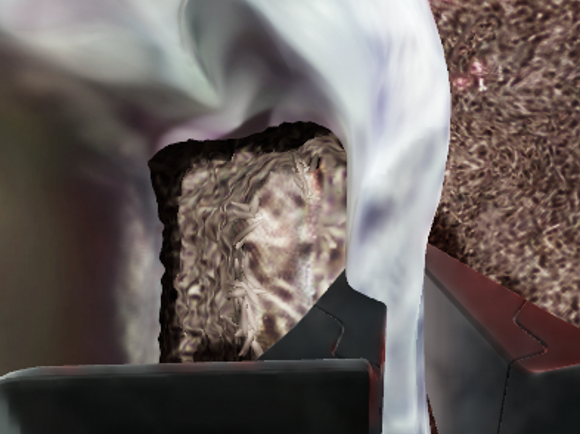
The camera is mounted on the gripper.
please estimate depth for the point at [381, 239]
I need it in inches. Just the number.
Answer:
3.0
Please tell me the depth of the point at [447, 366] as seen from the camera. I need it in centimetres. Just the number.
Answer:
7.8
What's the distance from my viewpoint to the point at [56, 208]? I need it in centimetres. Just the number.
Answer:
14.6
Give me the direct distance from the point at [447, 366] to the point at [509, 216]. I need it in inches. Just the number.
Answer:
14.1
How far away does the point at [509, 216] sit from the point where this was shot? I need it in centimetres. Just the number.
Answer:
40.1
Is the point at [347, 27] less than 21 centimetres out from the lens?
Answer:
yes
